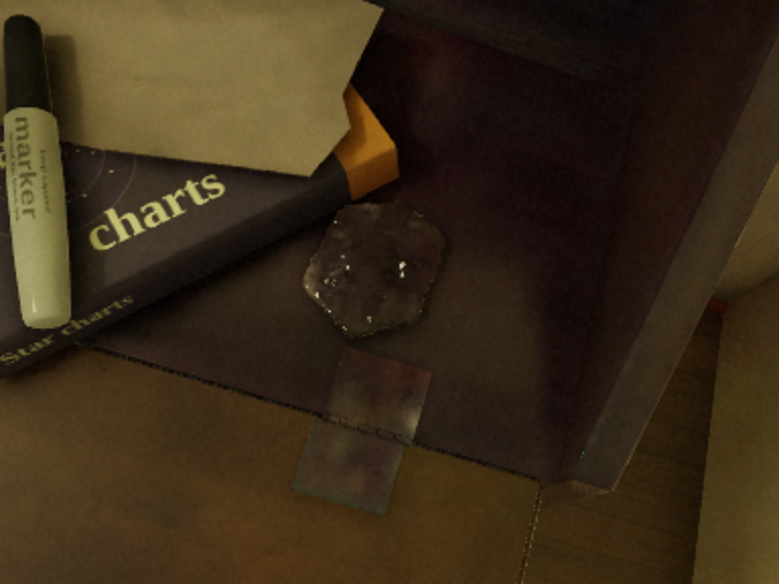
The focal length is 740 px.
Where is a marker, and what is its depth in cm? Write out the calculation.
Pixel: (25, 159)
Endpoints: (28, 107), (48, 328)
Size in pixels = √((48 - 28)² + (328 - 107)²) = 222 px
Physical size ≈ 9.0 cm
Distance = focal length · physical size / size in pixels = 740 · 9.0 / 222 = 30.0 cm
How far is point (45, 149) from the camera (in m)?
0.29
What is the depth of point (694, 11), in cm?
35.2
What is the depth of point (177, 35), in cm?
33.5
